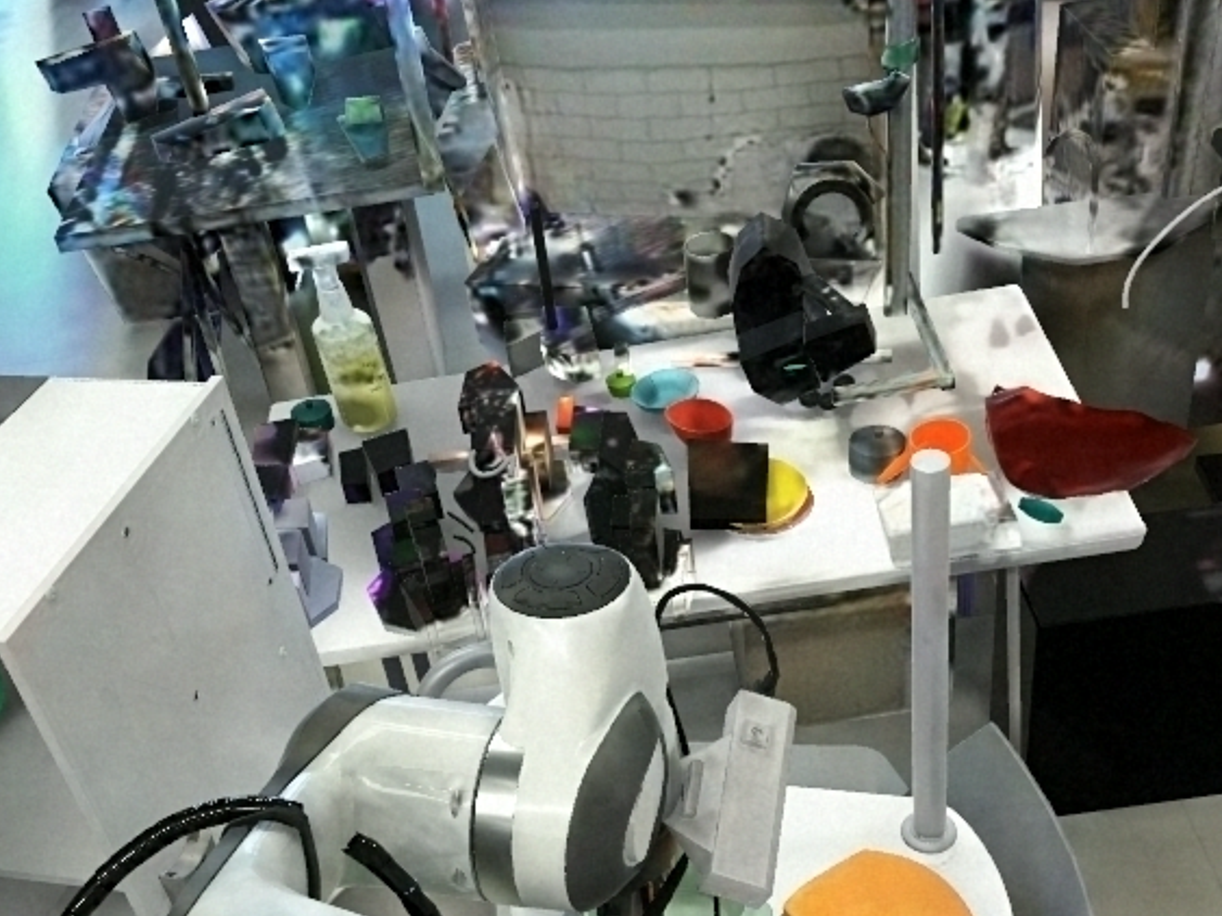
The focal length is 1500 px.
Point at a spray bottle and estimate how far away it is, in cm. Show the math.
Position in the image: (357, 348)
Edge pixels: (315, 245), (374, 431)
Span in the image = sqrt((374 - 315)**2 + (431 - 245)**2) = 195 px
Actual span ~ 28.4 cm
Depth = focal length * actual span / span in the image = 1500 * 28.4 / 195 = 218.5 cm
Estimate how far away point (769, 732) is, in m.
0.884
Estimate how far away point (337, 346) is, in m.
2.099
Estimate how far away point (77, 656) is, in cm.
94.2
